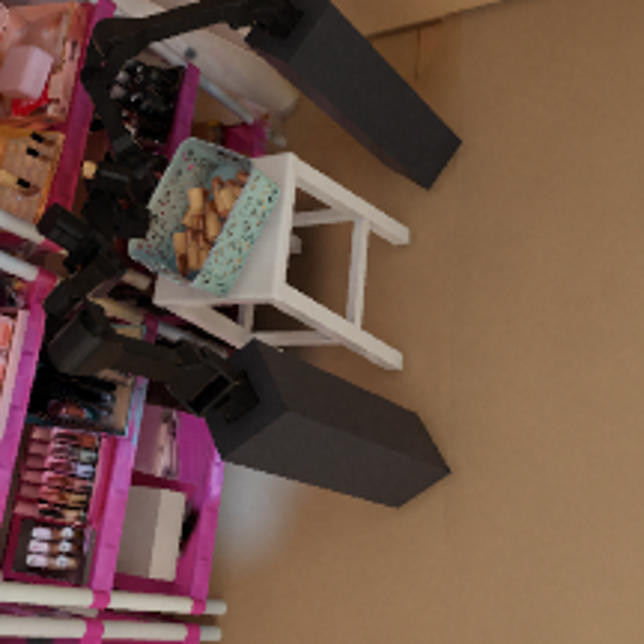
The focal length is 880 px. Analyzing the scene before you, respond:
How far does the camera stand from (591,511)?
1.767 metres

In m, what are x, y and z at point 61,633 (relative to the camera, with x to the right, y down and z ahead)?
(-0.481, 0.554, 1.667)

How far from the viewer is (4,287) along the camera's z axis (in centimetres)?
159.1

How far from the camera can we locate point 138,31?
1425mm

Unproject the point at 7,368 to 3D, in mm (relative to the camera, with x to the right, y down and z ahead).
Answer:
(-563, 80, 1544)

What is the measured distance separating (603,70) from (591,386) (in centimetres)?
69.3

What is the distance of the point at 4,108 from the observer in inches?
68.54

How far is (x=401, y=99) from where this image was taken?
185.5 cm

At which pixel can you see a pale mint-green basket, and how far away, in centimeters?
(171, 213), 173.1 centimeters

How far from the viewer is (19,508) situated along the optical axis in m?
1.754

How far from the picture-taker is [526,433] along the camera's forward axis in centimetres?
185.8

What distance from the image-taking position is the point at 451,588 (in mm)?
1858

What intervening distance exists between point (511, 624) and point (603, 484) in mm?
308
